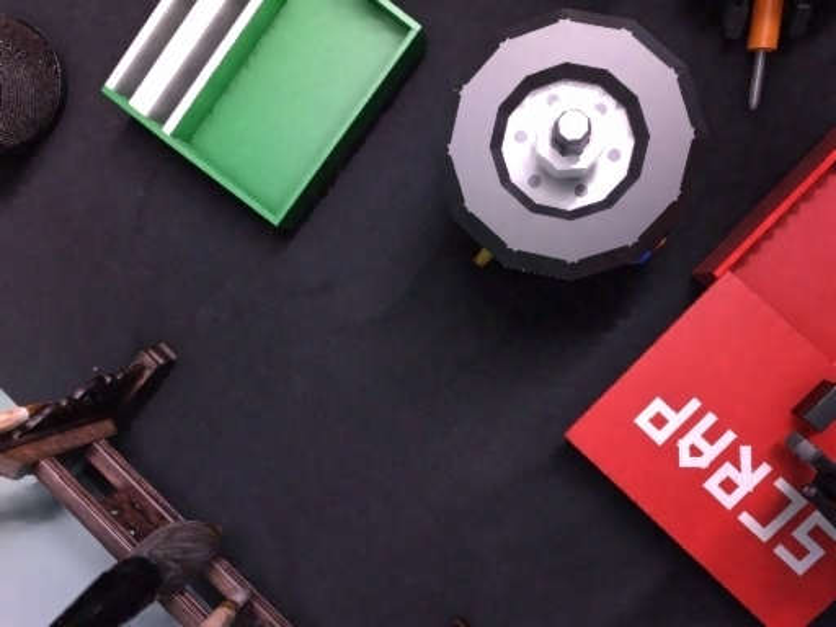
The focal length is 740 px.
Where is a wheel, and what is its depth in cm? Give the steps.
Position in the image: (518, 201)
Edges: (441, 182), (698, 103)
Size in pixels = √((698 − 441)² + (182 − 103)²) = 269 px
Actual size ≈ 11.4 cm
Distance = focal length × actual size ÷ size in pixels = 740 × 11.4 ÷ 269 = 31.4 cm
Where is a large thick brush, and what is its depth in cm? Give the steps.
Position in the image: (173, 560)
Edges: (121, 560), (153, 602)
Size in pixels = √((153 − 121)² + (602 − 560)²) = 53 px
Actual size ≈ 2.4 cm
Distance = focal length × actual size ÷ size in pixels = 740 × 2.4 ÷ 53 = 33.5 cm
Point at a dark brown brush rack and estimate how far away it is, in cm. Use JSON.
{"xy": [48, 440], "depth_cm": 39.2}
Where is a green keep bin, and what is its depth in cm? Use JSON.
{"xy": [307, 90], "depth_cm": 43.8}
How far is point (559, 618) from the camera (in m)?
0.447
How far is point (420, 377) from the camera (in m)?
0.452
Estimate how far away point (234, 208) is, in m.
0.465
